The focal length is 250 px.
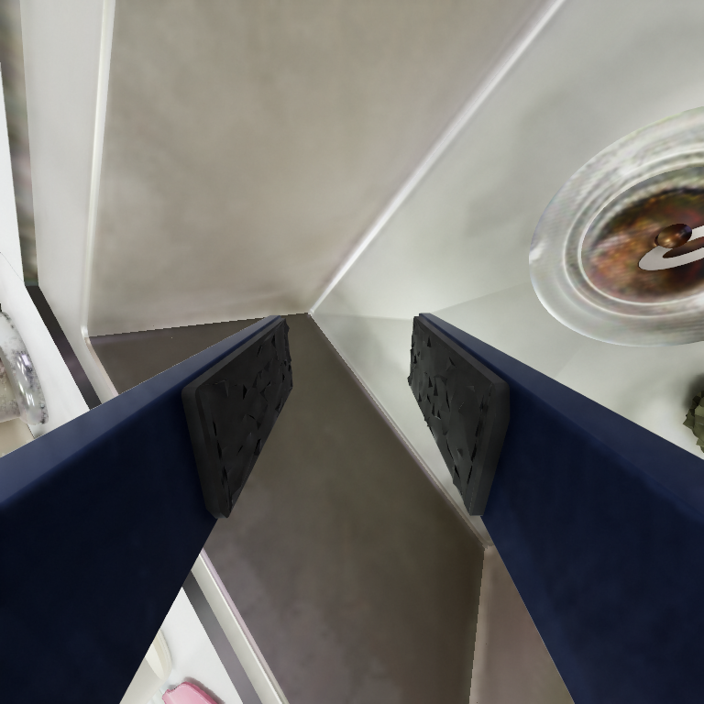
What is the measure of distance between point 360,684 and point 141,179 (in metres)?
0.29

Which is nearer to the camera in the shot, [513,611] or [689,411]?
[689,411]

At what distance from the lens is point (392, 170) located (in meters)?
0.20

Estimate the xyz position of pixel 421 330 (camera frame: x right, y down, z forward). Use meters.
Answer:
(0.020, -0.006, 0.071)

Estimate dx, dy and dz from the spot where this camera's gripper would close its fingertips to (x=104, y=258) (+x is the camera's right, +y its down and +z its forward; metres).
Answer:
(-0.129, -0.050, 0.045)

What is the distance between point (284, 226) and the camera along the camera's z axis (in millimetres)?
186

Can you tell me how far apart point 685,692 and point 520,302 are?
241 millimetres

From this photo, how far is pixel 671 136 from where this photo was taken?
0.15 meters

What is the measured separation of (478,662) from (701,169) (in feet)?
1.20

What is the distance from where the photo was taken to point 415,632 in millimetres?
179

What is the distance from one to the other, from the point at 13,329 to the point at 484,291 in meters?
0.44

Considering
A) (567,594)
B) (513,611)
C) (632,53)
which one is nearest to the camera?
(567,594)

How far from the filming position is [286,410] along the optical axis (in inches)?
8.69

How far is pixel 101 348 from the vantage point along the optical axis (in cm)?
16.3

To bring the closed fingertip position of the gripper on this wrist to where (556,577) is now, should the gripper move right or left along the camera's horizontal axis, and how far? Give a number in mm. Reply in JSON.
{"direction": "right", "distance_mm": 23}

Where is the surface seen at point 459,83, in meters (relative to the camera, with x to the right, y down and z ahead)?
(0.075, -0.186, 0.174)

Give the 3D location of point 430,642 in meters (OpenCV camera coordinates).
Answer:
(0.057, 0.211, 0.181)

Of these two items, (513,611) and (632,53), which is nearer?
(632,53)

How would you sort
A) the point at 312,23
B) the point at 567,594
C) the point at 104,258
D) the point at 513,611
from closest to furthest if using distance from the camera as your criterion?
the point at 567,594, the point at 312,23, the point at 104,258, the point at 513,611

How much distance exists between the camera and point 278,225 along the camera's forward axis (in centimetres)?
18.1

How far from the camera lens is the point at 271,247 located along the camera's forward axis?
195mm

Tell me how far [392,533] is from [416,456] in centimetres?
9.0

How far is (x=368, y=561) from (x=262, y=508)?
0.09 meters

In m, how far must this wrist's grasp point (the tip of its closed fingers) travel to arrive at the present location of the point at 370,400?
0.22

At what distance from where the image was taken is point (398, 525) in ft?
0.73

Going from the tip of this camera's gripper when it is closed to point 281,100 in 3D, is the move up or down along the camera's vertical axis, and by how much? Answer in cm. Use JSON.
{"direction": "up", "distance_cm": 12.2}

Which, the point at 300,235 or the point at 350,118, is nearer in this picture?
the point at 350,118
